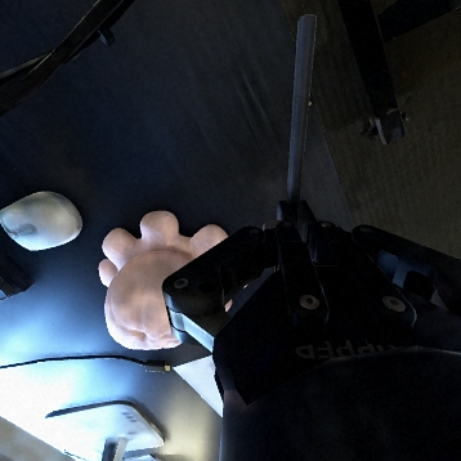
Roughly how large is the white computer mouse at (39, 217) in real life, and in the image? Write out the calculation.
Actual size ≈ 6.1 cm
Opposite edges: (28, 195), (54, 246)
Size in the image = √((54 − 28)² + (246 − 195)²) = 57 px
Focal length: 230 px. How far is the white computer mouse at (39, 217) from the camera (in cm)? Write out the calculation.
Distance from the camera = focal length × actual size / size in the image = 230 × 6.1 / 57 = 24.6 cm
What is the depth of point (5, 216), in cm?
24.6
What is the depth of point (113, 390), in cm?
42.7
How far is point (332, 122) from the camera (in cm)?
88.8
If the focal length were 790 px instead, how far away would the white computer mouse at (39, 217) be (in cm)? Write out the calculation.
Distance from the camera = focal length × actual size / size in the image = 790 × 6.1 / 57 = 84.5 cm
